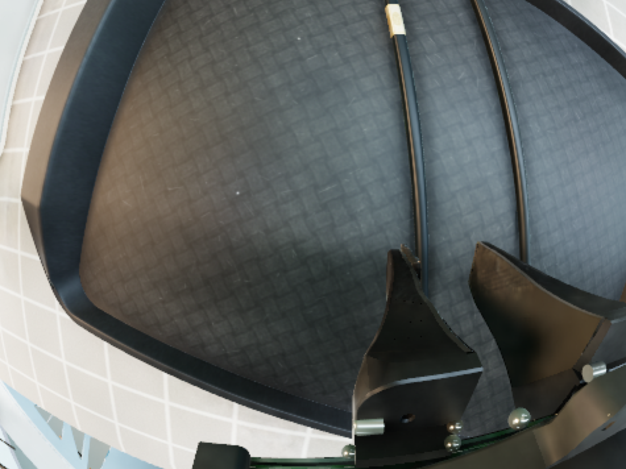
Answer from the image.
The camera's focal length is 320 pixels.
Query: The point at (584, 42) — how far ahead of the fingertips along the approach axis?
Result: ~8.2 centimetres
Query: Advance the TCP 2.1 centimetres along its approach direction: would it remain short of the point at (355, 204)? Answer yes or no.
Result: yes
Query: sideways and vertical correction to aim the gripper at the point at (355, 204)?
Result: left by 2.9 centimetres, then up by 0.7 centimetres
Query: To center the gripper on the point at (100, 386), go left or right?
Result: left
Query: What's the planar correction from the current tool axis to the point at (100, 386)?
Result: left by 20.3 centimetres, then down by 11.9 centimetres
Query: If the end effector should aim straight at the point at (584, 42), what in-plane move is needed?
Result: right by 13.5 centimetres, then up by 12.3 centimetres
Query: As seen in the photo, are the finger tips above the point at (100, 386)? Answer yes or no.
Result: yes
